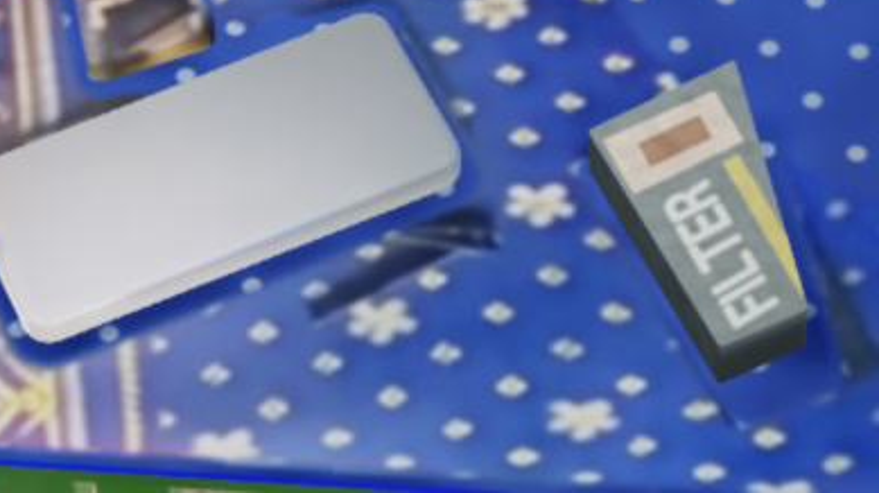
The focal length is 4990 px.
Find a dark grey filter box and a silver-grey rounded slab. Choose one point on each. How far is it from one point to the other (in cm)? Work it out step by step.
Dark grey filter box: pixel (728, 222), depth ≈ 160.7 cm
Silver-grey rounded slab: pixel (206, 211), depth ≈ 163.8 cm
Offset in the image plane ≈ 16.8 cm
Depth offset = 163.8 − 160.7 = 3.1 cm
Straight-line distance = √(offset in the image plane² + depth offset²) = √(16.8² + 3.1²) = 17.1 cm
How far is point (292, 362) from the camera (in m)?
1.61
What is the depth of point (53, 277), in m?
1.63
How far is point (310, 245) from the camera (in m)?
1.64
